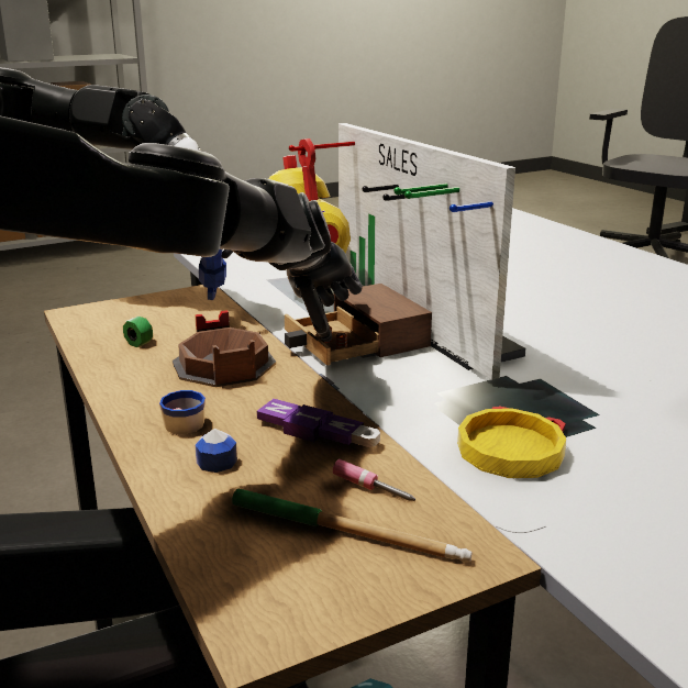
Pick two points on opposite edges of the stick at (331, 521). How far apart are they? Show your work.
Physical size ≈ 21.7 cm
Edges: (233, 495), (471, 558)
Size in the image = √((471 - 233)² + (558 - 495)²) = 246 px
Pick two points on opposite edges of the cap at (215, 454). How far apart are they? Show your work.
Physical size ≈ 4.3 cm
Edges: (214, 428), (217, 472)
Size in the image = √((217 - 214)² + (472 - 428)²) = 44 px
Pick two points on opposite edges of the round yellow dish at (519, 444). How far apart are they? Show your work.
Physical size ≈ 10.4 cm
Edges: (458, 433), (564, 453)
Size in the image = √((564 - 458)² + (453 - 433)²) = 108 px
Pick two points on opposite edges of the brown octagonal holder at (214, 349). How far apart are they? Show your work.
Physical size ≈ 10.9 cm
Edges: (179, 354), (265, 342)
Size in the image = √((265 - 179)² + (354 - 342)²) = 87 px
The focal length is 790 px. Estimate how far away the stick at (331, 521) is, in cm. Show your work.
Distance = focal length × physical size / size in the image = 790 × 21.7 / 246 = 69.7 cm
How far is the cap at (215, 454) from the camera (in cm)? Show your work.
Distance = focal length × physical size / size in the image = 790 × 4.3 / 44 = 77.2 cm
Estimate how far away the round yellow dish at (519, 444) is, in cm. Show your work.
Distance = focal length × physical size / size in the image = 790 × 10.4 / 108 = 76.1 cm
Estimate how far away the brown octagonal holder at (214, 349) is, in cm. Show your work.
Distance = focal length × physical size / size in the image = 790 × 10.9 / 87 = 99.0 cm
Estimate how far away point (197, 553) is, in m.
0.67
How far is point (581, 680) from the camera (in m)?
1.48
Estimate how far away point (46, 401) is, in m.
2.56
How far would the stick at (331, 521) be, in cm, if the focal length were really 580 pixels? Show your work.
Distance = focal length × physical size / size in the image = 580 × 21.7 / 246 = 51.2 cm
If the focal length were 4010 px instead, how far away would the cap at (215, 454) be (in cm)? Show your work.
Distance = focal length × physical size / size in the image = 4010 × 4.3 / 44 = 391.9 cm
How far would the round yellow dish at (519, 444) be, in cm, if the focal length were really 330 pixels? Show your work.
Distance = focal length × physical size / size in the image = 330 × 10.4 / 108 = 31.8 cm
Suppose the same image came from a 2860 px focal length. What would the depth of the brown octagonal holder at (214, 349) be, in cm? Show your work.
Distance = focal length × physical size / size in the image = 2860 × 10.9 / 87 = 358.3 cm
